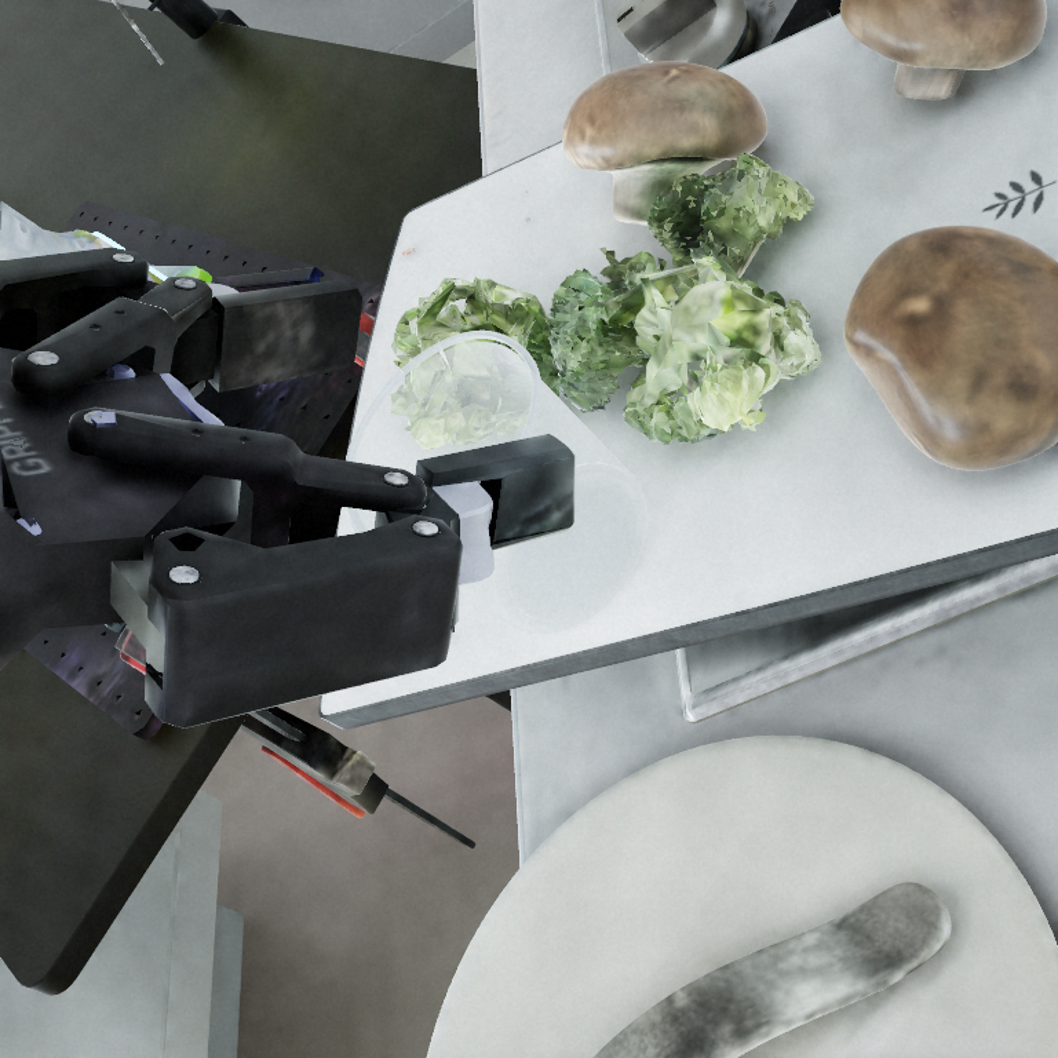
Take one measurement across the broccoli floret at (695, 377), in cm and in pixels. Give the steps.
True span ≈ 5.6 cm
Edges: (657, 440), (755, 281)
Apparent span = √((755 − 657)² + (440 − 281)²) = 187 px
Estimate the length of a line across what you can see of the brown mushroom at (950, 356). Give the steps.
True span ≈ 5.9 cm
Edges: (950, 225), (950, 468)
Apparent span = 468 − 225 = 243 px
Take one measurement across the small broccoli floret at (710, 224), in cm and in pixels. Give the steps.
True span ≈ 4.0 cm
Edges: (672, 261), (771, 168)
Apparent span = √((771 − 672)² + (261 − 168)²) = 136 px
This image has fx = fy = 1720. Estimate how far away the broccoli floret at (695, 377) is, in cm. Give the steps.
Distance from the camera = focal length × true span ÷ apparent span = 1720 × 5.6 ÷ 187 = 51.5 cm
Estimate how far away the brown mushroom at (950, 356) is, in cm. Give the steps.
Distance from the camera = focal length × true span ÷ apparent span = 1720 × 5.9 ÷ 243 = 41.8 cm
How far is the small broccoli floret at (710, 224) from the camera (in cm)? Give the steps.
Distance from the camera = focal length × true span ÷ apparent span = 1720 × 4.0 ÷ 136 = 50.6 cm
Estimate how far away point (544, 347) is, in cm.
52.5
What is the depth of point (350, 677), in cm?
31.4
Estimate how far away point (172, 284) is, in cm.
39.3
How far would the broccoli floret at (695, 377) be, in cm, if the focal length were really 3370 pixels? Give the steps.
Distance from the camera = focal length × true span ÷ apparent span = 3370 × 5.6 ÷ 187 = 100.9 cm
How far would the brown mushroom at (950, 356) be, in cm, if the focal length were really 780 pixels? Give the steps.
Distance from the camera = focal length × true span ÷ apparent span = 780 × 5.9 ÷ 243 = 18.9 cm
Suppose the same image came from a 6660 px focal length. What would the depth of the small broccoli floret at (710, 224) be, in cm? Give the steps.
Distance from the camera = focal length × true span ÷ apparent span = 6660 × 4.0 ÷ 136 = 195.9 cm
